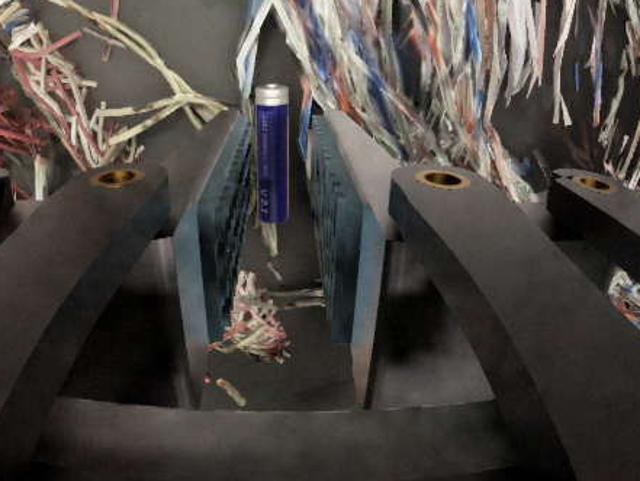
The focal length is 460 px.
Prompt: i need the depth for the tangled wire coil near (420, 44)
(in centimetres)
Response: I'd say 10.3 cm.

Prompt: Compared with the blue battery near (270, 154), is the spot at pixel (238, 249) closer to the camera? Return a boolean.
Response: true

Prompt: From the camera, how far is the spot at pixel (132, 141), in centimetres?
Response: Estimated at 14.1 cm.

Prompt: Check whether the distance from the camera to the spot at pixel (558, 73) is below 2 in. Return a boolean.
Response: false

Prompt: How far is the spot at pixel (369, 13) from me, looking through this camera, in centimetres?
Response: I'd say 10.4 cm.

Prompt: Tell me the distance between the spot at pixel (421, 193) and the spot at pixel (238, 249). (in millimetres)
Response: Close to 48 mm.

